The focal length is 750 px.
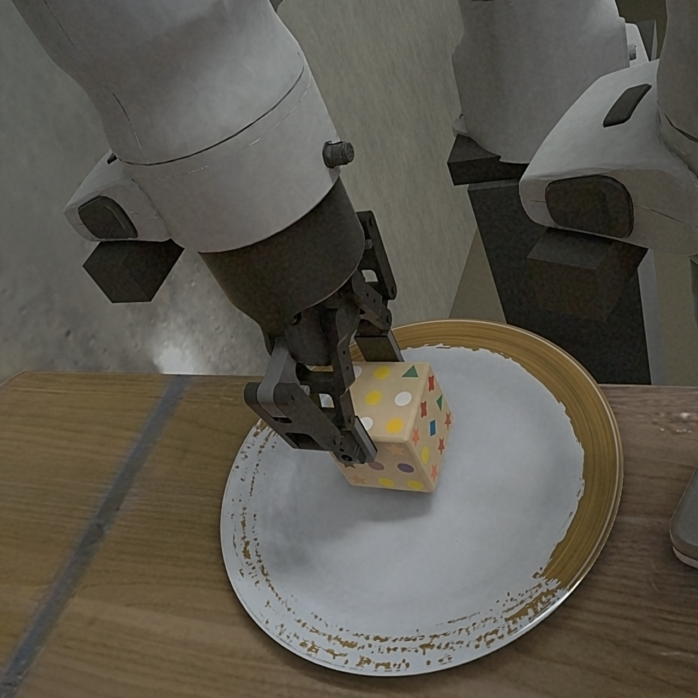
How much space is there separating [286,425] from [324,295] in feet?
0.224

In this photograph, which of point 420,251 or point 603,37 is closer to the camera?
point 603,37

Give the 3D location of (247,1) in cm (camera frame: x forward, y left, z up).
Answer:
(26.4, 3.6, 12.3)

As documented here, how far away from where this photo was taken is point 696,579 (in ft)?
1.273

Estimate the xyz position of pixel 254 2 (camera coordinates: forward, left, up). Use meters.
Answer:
(0.269, 0.034, 0.125)

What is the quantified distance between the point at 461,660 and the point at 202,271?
2.475ft

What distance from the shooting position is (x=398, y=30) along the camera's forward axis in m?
1.643

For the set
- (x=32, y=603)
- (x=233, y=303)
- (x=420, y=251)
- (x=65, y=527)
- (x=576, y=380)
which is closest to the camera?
(x=233, y=303)

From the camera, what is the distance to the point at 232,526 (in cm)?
49.6

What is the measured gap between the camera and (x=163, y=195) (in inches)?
11.71

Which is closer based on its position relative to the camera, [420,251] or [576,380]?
[576,380]

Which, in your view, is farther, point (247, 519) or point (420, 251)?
point (420, 251)

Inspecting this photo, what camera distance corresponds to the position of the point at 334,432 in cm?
38.2

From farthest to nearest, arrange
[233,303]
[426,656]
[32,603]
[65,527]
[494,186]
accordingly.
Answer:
[494,186] → [65,527] → [32,603] → [426,656] → [233,303]

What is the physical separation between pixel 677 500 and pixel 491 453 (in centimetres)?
11.3

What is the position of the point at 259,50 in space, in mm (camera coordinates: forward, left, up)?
(274, 33, 109)

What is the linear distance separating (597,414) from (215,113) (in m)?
0.300

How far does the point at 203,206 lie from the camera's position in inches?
11.62

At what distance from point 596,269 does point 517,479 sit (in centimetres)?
24.5

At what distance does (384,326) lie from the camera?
43.6 centimetres

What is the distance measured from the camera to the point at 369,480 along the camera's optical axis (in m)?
0.462

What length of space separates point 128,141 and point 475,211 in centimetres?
48.0

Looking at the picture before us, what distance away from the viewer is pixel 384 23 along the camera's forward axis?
1.577 m
